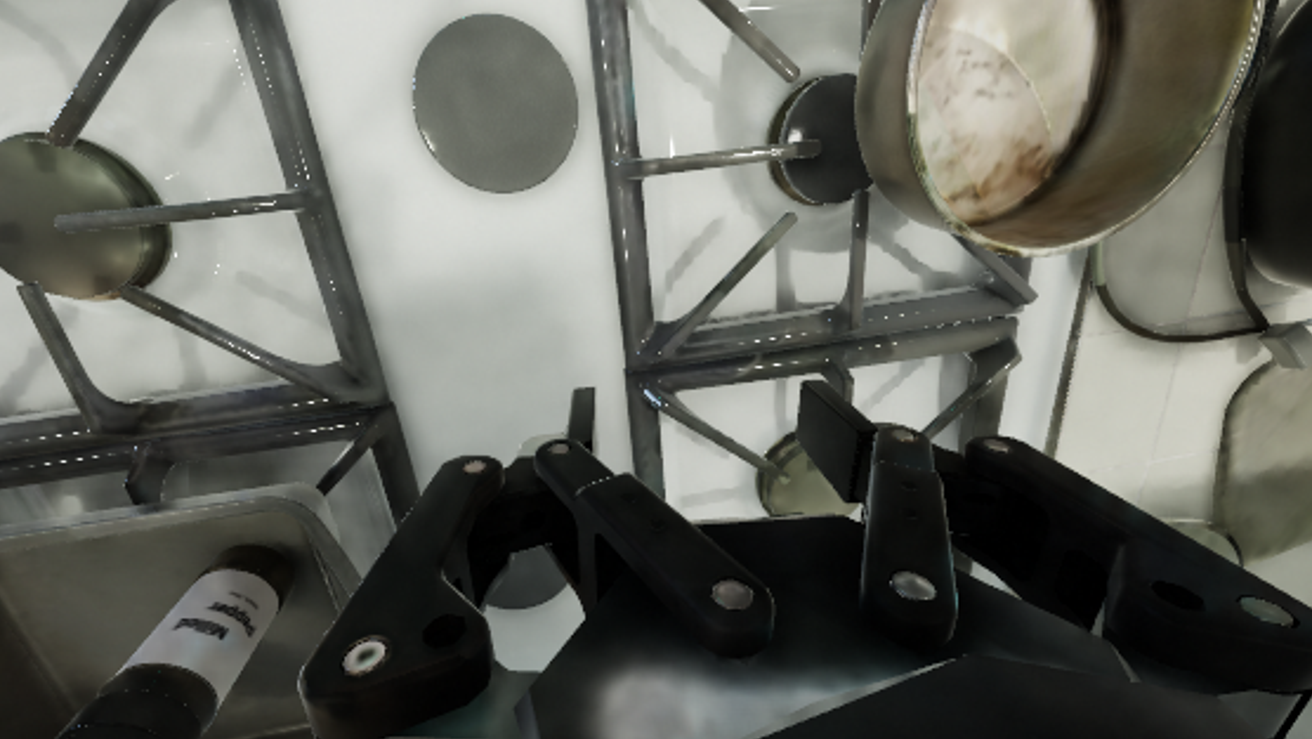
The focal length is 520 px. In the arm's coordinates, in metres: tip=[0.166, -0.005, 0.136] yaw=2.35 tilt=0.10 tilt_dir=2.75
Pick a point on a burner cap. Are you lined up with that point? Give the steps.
Burner cap: at (492, 116)
Where the gripper would land: (631, 312)
Gap right in the picture ≈ -0.069 m
Gap up in the picture ≈ 0.102 m
Picture right, in the arm's axes = (cos(yaw), sin(yaw)) = (cos(2.35), sin(2.35)) = (-0.703, 0.711)
Picture up, in the arm's axes = (-sin(yaw), cos(yaw)) = (-0.711, -0.703)
Move = gap right * picture right + gap up * picture up = -0.069 * (-0.703, 0.711) + 0.102 * (-0.711, -0.703) = (-0.024, -0.121) m
Goal = tip + move = (0.166, -0.005) + (-0.024, -0.121) = (0.142, -0.126) m
Length of the move = sqrt((-0.024)^2 + (-0.121)^2) = 0.123 m
Lined up (within 0.02 m)? 0.123 >= 0.02, so no
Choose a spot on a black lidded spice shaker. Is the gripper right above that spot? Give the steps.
Black lidded spice shaker: at (192, 655)
Where the gripper would land: (631, 312)
Gap right in the picture ≈ -0.211 m
Gap up in the picture ≈ -0.122 m
Picture right, in the arm's axes = (cos(yaw), sin(yaw)) = (cos(2.35), sin(2.35)) = (-0.703, 0.711)
Picture up, in the arm's axes = (-sin(yaw), cos(yaw)) = (-0.711, -0.703)
Move = gap right * picture right + gap up * picture up = -0.211 * (-0.703, 0.711) + (-0.122) * (-0.711, -0.703) = (0.235, -0.064) m
Goal = tip + move = (0.166, -0.005) + (0.235, -0.064) = (0.401, -0.069) m
Length of the move = sqrt(0.235^2 + (-0.064)^2) = 0.244 m
Lined up (within 0.02 m)? 0.244 >= 0.02, so no
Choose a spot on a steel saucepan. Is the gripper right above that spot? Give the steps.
Steel saucepan: at (1150, 15)
Where the gripper would land: (631, 312)
Gap right in the picture ≈ 0.247 m
Gap up in the picture ≈ 0.140 m
Picture right, in the arm's axes = (cos(yaw), sin(yaw)) = (cos(2.35), sin(2.35)) = (-0.703, 0.711)
Picture up, in the arm's axes = (-sin(yaw), cos(yaw)) = (-0.711, -0.703)
Move = gap right * picture right + gap up * picture up = 0.247 * (-0.703, 0.711) + 0.140 * (-0.711, -0.703) = (-0.273, 0.077) m
Goal = tip + move = (0.166, -0.005) + (-0.273, 0.077) = (-0.107, 0.072) m
Length of the move = sqrt((-0.273)^2 + 0.077^2) = 0.284 m
Lined up (within 0.02 m)? 0.284 >= 0.02, so no
